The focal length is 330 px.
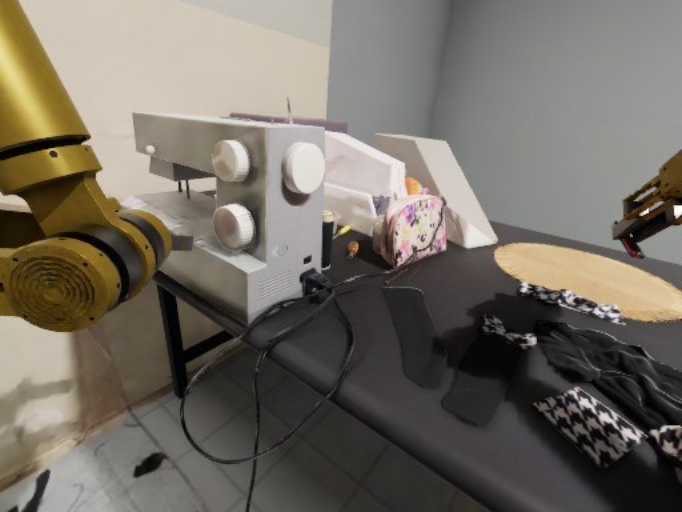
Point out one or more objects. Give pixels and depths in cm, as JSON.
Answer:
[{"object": "black power cord", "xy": [319, 282], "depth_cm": 54.1}, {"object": "flat dark cloth", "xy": [430, 350], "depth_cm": 46.3}, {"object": "grey sewing machine", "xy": [276, 214], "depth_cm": 46.6}, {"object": "crumpled black garment", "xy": [568, 352], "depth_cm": 47.5}, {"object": "pink floral pouch", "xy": [424, 216], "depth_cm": 71.9}, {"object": "houndstooth fabric square", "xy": [588, 428], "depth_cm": 36.0}]

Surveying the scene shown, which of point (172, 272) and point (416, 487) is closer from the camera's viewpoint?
point (172, 272)

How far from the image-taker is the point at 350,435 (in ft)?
3.969

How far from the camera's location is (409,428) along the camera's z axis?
349 mm

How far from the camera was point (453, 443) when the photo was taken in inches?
13.16

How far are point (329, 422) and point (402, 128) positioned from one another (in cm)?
189.9

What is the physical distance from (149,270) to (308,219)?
0.846 feet

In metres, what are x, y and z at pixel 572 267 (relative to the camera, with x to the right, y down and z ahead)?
(0.561, 0.027, 0.791)

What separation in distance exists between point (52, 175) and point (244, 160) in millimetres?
216

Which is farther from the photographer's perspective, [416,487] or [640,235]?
[416,487]

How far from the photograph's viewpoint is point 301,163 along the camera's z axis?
448 mm

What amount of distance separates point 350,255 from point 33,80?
1.850 feet

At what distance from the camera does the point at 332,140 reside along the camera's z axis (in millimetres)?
897

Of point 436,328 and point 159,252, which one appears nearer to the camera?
point 159,252

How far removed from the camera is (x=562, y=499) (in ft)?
0.957

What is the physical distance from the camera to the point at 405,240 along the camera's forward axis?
68.5cm

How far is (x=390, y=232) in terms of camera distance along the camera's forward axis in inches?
26.43

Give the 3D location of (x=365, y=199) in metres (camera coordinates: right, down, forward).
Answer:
(0.065, -0.150, 0.866)
